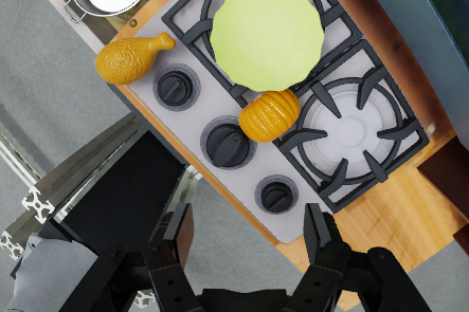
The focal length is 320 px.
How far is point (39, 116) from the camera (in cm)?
92.5
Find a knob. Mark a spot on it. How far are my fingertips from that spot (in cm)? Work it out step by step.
Where the fingertips would meet: pixel (248, 218), depth ≈ 17.7 cm
Knob: pixel (219, 152), depth ≈ 33.4 cm
Ahead = object depth - fingertip depth = 33.4 - 17.7 = 15.7 cm
Right of the fingertips ≈ -3.4 cm
Down from the fingertips ≈ -4.5 cm
Straight-line distance = sqrt(ahead^2 + right^2 + down^2) = sqrt(15.7^2 + (-3.4)^2 + (-4.5)^2) = 16.7 cm
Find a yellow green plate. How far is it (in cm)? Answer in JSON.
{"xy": [274, 41], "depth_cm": 28.8}
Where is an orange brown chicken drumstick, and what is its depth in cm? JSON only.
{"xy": [134, 66], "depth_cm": 27.9}
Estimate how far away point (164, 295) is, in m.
0.100
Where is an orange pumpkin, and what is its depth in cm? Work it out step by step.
Pixel: (267, 122)
Edge pixels: (246, 135), (294, 94)
Span in the image = sqrt((294 - 246)^2 + (135 - 94)^2) = 63 px
True span ≈ 6.3 cm
Depth = focal length * true span / span in the image = 320 * 6.3 / 63 = 32.0 cm
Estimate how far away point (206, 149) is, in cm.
34.2
